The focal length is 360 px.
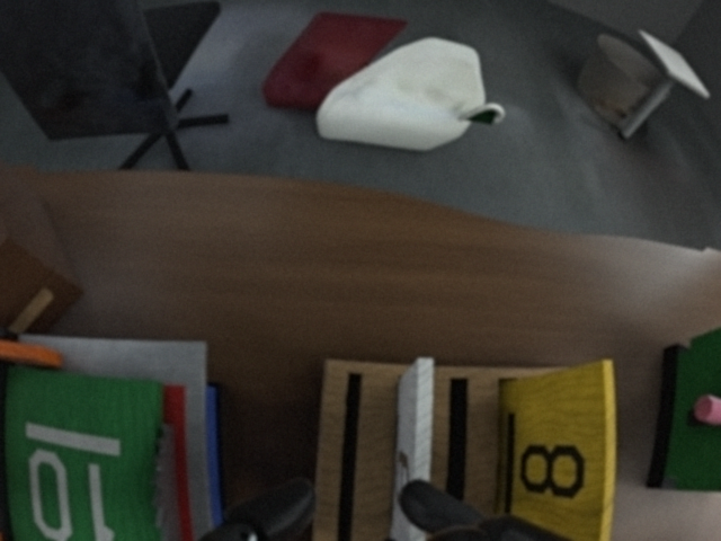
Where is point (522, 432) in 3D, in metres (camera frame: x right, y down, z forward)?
(0.098, 0.098, 0.191)

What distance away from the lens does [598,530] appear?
11.4 centimetres

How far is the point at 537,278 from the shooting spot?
29.3cm

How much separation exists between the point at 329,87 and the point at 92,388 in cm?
126.2

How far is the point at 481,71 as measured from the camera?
157.8 centimetres

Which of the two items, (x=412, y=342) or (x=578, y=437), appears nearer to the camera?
(x=578, y=437)

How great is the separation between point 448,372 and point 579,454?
0.316ft

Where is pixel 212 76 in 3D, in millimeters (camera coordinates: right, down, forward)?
(-672, -881, 1394)

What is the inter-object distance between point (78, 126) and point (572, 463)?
119.4cm

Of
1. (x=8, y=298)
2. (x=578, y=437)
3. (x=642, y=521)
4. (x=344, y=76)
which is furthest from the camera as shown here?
(x=344, y=76)

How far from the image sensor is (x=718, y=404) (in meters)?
0.165

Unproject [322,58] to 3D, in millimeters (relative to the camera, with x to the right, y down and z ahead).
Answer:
(-126, -706, 1065)

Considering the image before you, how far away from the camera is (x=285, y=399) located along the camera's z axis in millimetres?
238

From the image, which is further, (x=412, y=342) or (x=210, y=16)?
(x=210, y=16)

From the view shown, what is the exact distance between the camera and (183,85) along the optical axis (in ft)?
4.469

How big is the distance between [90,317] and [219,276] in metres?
0.121

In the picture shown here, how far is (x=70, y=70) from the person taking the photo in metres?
0.571

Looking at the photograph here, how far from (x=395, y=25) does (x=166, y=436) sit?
1208 mm

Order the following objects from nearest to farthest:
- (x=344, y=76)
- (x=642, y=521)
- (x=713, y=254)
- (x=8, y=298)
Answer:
(x=8, y=298), (x=642, y=521), (x=713, y=254), (x=344, y=76)

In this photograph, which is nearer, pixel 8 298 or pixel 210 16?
pixel 8 298

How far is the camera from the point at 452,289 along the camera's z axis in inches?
11.09

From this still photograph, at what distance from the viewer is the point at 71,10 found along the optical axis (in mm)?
432

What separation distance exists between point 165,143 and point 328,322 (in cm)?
132.6
